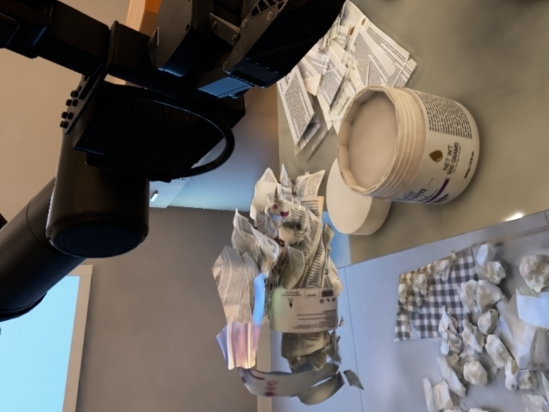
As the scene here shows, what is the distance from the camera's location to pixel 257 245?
626 mm

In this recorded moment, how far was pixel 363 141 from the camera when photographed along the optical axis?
37.1 cm

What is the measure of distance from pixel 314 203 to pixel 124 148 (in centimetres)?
27.4

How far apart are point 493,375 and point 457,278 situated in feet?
0.930

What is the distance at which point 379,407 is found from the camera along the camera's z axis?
1.633 metres

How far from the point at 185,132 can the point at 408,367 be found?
55.31 inches

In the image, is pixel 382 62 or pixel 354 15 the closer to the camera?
pixel 382 62

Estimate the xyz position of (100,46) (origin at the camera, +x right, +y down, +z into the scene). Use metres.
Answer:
(-0.105, -0.100, 0.277)

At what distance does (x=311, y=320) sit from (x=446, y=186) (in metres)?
0.282

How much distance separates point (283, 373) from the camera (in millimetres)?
570

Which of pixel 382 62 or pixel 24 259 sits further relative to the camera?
pixel 382 62

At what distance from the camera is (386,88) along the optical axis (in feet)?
1.074

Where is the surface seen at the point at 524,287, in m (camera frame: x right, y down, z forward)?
(0.669, 0.221, 1.075)

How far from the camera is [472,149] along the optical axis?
0.335 meters

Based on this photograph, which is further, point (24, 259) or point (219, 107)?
point (24, 259)

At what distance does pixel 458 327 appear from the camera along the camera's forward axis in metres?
1.283

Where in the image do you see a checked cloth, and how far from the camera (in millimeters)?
(434, 282), 1387 millimeters

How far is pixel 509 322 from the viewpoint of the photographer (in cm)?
108.3
